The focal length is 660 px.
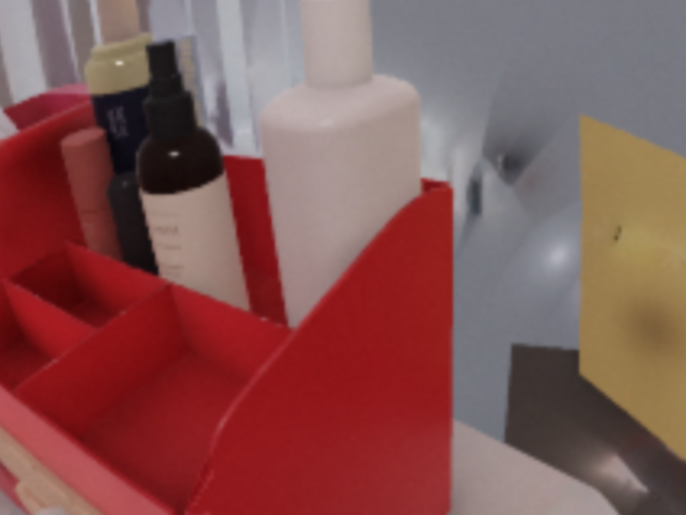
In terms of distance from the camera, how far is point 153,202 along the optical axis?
302mm

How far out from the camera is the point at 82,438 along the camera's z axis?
0.947 feet

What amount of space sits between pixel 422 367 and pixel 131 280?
161mm

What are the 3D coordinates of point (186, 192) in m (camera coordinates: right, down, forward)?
(-0.072, -0.031, 0.298)

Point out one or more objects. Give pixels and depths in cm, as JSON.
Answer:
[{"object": "dark bottle", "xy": [199, 195], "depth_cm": 30.1}, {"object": "white bottle", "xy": [373, 170], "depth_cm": 24.5}]

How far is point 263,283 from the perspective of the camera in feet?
1.290

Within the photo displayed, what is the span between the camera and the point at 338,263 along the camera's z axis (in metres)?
0.255

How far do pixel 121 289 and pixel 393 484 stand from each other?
0.599 ft

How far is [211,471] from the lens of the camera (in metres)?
0.205

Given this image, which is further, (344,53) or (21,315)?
(21,315)

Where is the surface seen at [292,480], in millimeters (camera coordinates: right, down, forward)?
(-21, 85, 244)

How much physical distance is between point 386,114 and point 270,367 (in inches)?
3.95

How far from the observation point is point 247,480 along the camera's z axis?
0.727 ft

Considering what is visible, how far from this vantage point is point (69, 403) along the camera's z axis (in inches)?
11.14

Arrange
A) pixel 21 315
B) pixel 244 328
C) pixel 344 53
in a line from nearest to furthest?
pixel 344 53, pixel 244 328, pixel 21 315

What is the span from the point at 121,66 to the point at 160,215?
9.3 cm

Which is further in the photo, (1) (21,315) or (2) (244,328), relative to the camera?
(1) (21,315)

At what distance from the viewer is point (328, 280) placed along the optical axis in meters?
0.259
